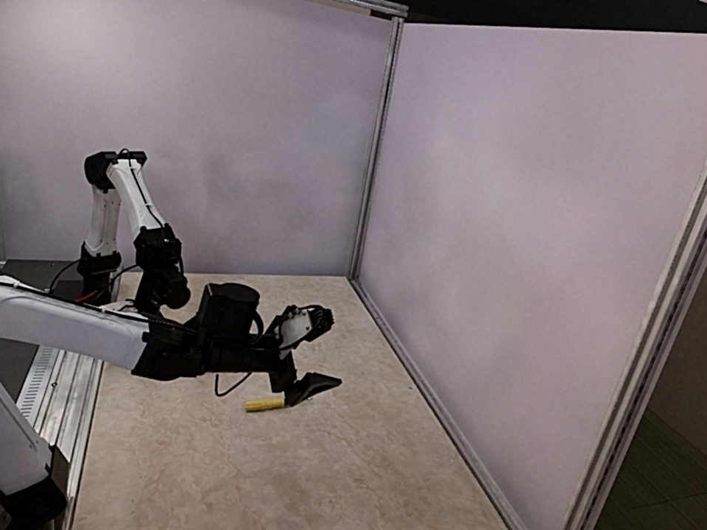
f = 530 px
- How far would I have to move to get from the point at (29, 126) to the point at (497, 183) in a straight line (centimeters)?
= 123.1
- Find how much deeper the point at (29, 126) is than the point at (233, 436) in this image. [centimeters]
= 41.5
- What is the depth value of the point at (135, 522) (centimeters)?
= 86.3
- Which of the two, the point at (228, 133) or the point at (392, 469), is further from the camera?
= point at (228, 133)
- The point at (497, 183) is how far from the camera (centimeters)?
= 110.5
